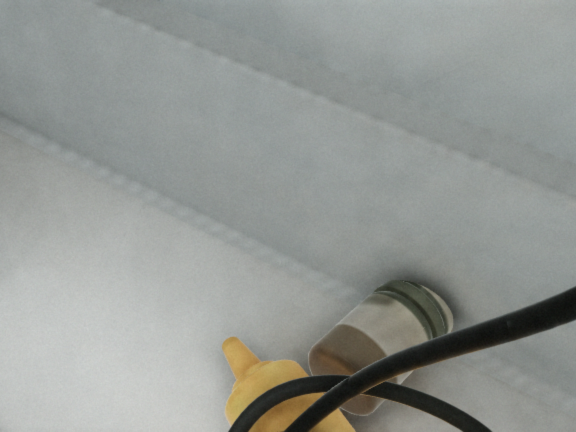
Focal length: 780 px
Prompt: what depth is the surface at (331, 16) at
Reply in plain English.
Response: The depth is 27.8 centimeters.

Prompt: How far away from the viewer does the surface at (113, 316) sit? Reply in plain English.
Response: Maybe 33.4 centimeters.

Prompt: I want to know how far the surface at (96, 389) is from the camera. Reply in plain English.
Response: 31.0 centimeters from the camera.

Prompt: Tell me how far into the scene the surface at (336, 353) sits, measured from the camera. Reply in plain English.
Response: The camera is 28.7 centimeters from the surface at (336, 353).

Prompt: how far away is the surface at (555, 168) from the camera in this shot
Reply in plain English.
Response: It's 26.1 centimeters away.

Prompt: What's the range from the camera to the surface at (352, 377)? Reply in plain English.
Response: 22.2 centimeters from the camera.

